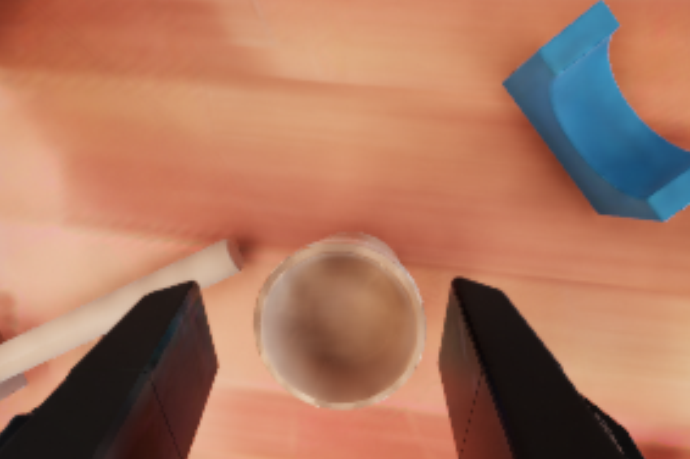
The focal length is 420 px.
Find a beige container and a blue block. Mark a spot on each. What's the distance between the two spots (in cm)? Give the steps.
Beige container: pixel (345, 299), depth ≈ 13.0 cm
Blue block: pixel (569, 96), depth ≈ 12.5 cm
Difference across the image ≈ 9.0 cm
Depth difference = 13.0 - 12.5 = 0.5 cm
Distance = sqrt(difference across the image^2 + depth difference^2) = sqrt(9.0^2 + 0.5^2) = 9.0 cm
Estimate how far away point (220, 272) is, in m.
0.152
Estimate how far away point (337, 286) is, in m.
0.129
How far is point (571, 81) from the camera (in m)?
0.122
